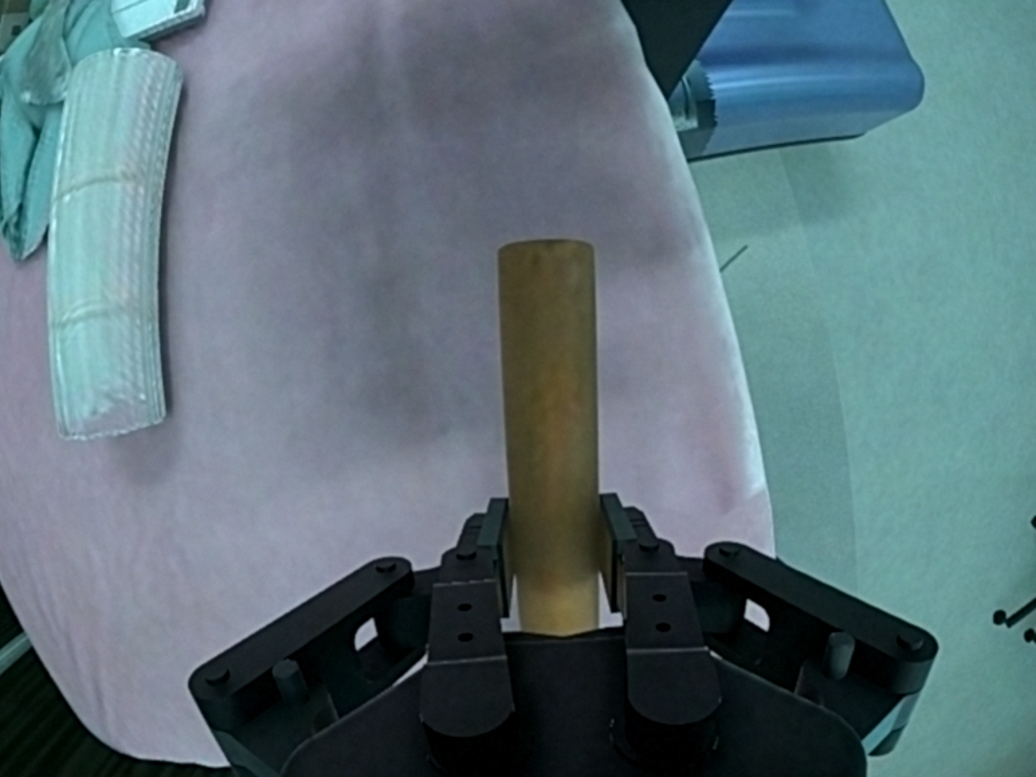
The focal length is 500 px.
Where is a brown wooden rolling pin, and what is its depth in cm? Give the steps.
Pixel: (542, 411)
Edge pixels: (504, 438), (598, 436)
Size in the image = √((598 - 504)² + (438 - 436)²) = 94 px
Physical size ≈ 2.5 cm
Distance from the camera = focal length · physical size / size in the image = 500 · 2.5 / 94 = 13.3 cm
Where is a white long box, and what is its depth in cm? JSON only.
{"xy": [185, 15], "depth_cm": 16.6}
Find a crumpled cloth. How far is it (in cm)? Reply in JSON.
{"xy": [43, 215], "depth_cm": 18.8}
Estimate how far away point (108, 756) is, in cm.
50.4
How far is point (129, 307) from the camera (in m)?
0.186
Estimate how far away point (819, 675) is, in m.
0.073
